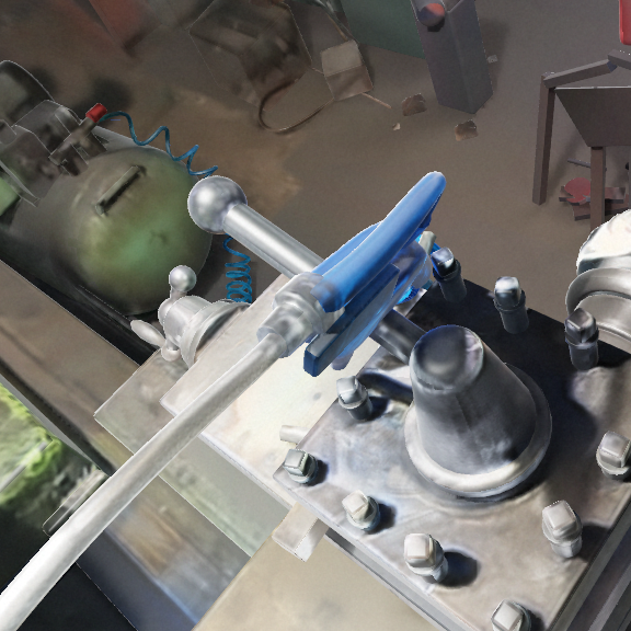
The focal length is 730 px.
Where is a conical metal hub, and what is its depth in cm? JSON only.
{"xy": [469, 435], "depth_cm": 28.0}
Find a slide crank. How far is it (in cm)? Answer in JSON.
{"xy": [190, 325], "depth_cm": 53.3}
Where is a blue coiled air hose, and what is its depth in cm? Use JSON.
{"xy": [142, 144], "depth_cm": 160.0}
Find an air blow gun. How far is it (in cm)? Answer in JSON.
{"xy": [342, 288], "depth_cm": 21.5}
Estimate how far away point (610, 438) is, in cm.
28.3
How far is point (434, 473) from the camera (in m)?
0.304
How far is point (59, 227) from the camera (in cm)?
151.0
